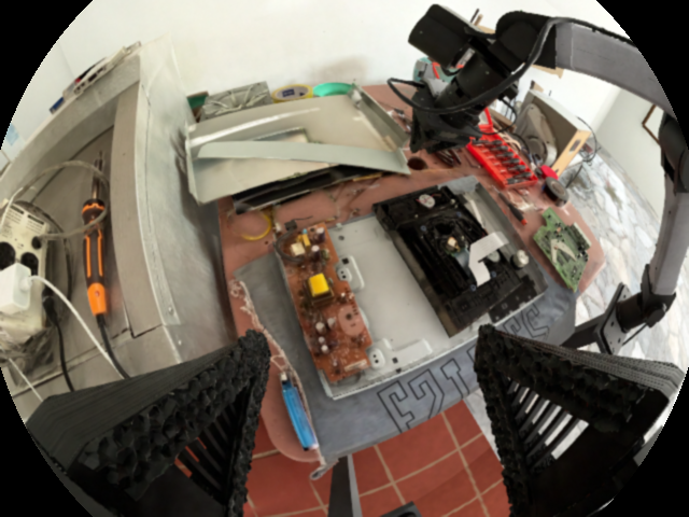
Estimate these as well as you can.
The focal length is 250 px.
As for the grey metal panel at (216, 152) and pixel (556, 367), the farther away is the grey metal panel at (216, 152).
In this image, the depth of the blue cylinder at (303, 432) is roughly 21.5 cm.
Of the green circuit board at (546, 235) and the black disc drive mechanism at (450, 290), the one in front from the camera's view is the black disc drive mechanism.
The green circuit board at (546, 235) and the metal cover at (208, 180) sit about 58.8 cm from each other.
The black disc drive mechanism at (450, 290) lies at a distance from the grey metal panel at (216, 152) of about 41.8 cm.
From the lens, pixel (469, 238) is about 33.1 cm away.
